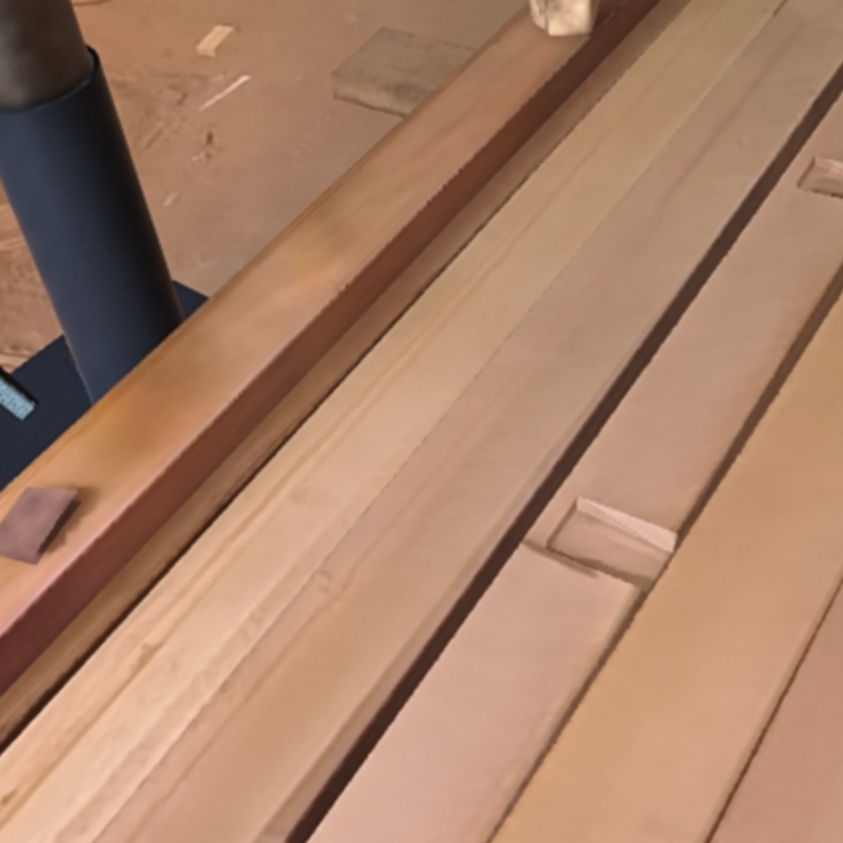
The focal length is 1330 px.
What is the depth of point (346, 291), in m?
1.16
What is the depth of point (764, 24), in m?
1.50
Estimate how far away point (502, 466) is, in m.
1.04
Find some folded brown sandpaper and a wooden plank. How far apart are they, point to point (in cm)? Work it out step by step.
Folded brown sandpaper: pixel (22, 543), depth ≈ 96.0 cm
Wooden plank: pixel (128, 488), depth ≈ 100.1 cm
Gap in the image plane ≈ 7.8 cm
Depth gap = 100.1 − 96.0 = 4.1 cm
Total distance = √(gap in the image plane² + depth gap²) = √(7.8² + 4.1²) = 8.8 cm
